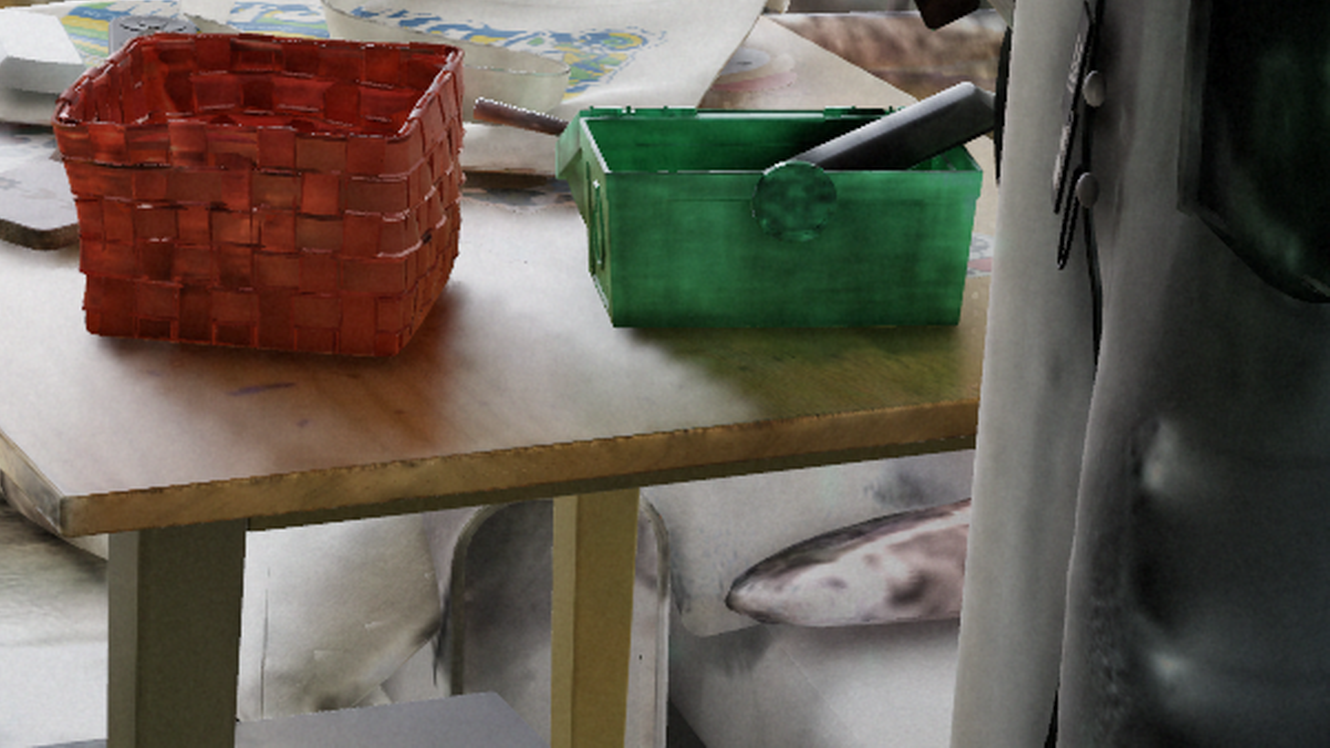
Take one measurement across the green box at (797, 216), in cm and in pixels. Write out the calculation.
Real size ≈ 14.5 cm
Edges: (582, 216), (973, 216)
Size in the image = 973 - 582 = 391 px
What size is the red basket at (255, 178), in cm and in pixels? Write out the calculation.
Real size ≈ 14.7 cm
Edges: (68, 181), (460, 202)
Size in the image = √((460 - 68)² + (202 - 181)²) = 393 px
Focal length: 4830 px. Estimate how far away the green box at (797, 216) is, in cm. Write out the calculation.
Distance = focal length × real size / size in the image = 4830 × 14.5 / 391 = 179.1 cm
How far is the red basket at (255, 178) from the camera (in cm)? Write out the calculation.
Distance = focal length × real size / size in the image = 4830 × 14.7 / 393 = 180.7 cm
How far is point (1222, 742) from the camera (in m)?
1.257
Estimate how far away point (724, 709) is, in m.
3.003
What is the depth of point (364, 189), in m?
1.681
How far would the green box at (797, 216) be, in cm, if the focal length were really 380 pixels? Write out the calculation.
Distance = focal length × real size / size in the image = 380 × 14.5 / 391 = 14.1 cm
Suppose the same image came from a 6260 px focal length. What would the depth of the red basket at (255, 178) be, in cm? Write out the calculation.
Distance = focal length × real size / size in the image = 6260 × 14.7 / 393 = 234.2 cm
